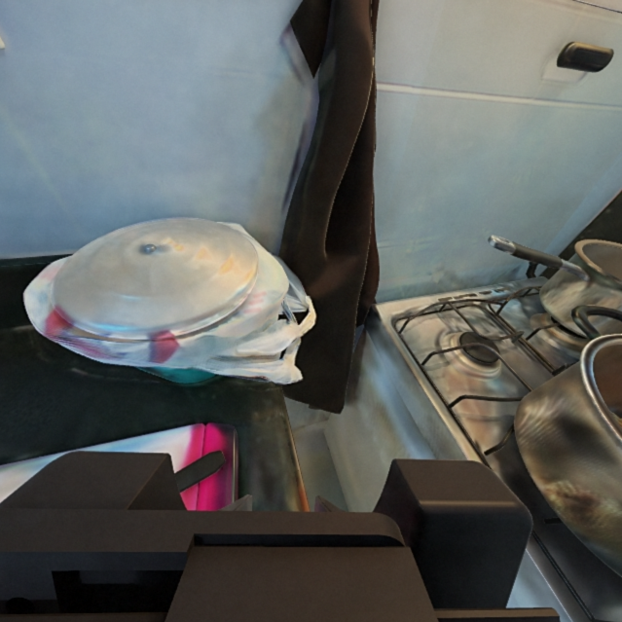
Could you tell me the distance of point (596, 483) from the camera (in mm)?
205

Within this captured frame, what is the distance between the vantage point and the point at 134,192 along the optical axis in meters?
0.306

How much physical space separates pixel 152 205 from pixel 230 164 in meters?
0.117

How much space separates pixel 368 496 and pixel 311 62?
86.0 centimetres

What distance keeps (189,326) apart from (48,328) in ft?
0.352

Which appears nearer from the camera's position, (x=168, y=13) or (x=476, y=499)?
(x=476, y=499)

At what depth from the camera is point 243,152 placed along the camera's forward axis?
1.020ft

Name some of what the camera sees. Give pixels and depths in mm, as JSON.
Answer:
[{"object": "pan support", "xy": [519, 340], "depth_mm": 450}, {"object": "round metal lid", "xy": [173, 267], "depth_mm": 221}, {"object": "long dark spoon", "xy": [202, 470], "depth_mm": 236}]

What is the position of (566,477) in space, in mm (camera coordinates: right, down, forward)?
(236, 154, 226)

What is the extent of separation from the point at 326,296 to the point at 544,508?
1.190 feet

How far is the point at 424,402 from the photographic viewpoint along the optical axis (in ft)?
1.176

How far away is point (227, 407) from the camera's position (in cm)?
31.0

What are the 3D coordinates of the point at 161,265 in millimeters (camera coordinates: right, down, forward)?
(-136, -41, 219)

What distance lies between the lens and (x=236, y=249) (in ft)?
0.869

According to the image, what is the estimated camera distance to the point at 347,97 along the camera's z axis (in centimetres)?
24.0

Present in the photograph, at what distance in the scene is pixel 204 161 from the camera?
305 millimetres

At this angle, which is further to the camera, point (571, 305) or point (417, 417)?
point (571, 305)

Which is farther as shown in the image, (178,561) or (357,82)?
(357,82)
